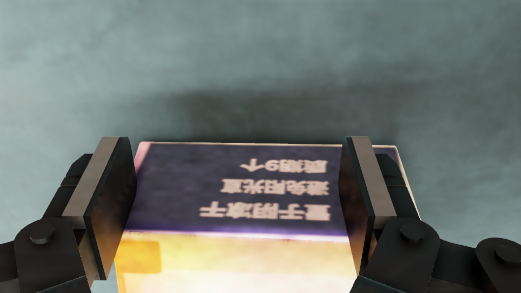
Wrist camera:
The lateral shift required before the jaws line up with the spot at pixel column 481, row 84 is 3.3 inches right.
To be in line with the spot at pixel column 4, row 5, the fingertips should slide 2.9 inches left.
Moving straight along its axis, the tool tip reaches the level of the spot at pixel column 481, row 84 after 1.2 inches.
